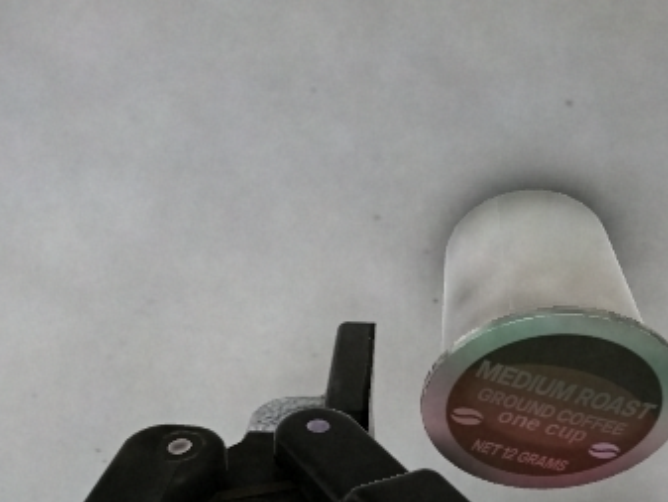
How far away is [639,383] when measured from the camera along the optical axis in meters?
0.148

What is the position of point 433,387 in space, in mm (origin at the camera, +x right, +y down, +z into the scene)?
(18, 25, 153)

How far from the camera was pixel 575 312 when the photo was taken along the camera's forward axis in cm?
14.0

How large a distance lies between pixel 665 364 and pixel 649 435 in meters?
0.020

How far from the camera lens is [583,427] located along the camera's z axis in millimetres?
156

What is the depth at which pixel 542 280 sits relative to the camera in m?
0.153

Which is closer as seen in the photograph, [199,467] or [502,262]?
[199,467]

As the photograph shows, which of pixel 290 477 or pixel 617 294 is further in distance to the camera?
pixel 617 294

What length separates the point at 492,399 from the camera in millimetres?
153

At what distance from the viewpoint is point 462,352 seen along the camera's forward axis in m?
0.147

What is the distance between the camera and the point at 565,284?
5.96 inches

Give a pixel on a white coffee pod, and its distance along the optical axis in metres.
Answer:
(563, 266), 0.156 metres

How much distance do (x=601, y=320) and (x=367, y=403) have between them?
0.043 metres

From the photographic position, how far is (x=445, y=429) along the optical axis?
0.160m

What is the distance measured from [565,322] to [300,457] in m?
0.055

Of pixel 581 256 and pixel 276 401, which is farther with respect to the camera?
pixel 581 256

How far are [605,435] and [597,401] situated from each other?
1.0cm

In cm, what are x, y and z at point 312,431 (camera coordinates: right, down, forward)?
(-0.3, 2.5, 11.8)
